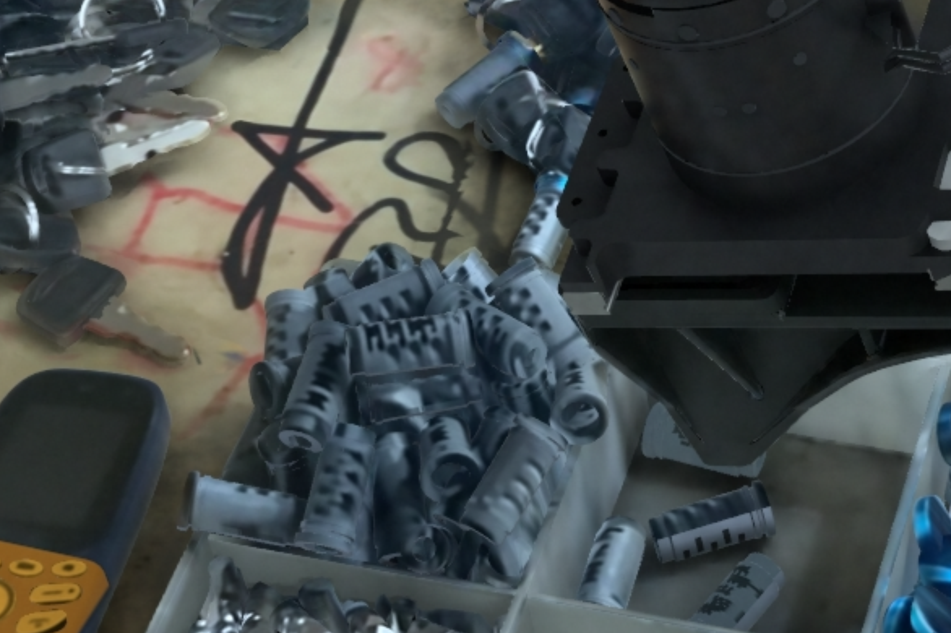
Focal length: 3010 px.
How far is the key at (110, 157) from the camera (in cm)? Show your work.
True span ≈ 5.4 cm
Opposite edges: (25, 186), (209, 125)
Apparent span = √((209 − 25)² + (186 − 125)²) = 194 px
Distance from the camera = focal length × true span / apparent span = 3010 × 5.4 / 194 = 83.8 cm
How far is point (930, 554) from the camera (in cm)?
71.9
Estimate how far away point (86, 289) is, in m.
0.841
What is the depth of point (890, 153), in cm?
60.9
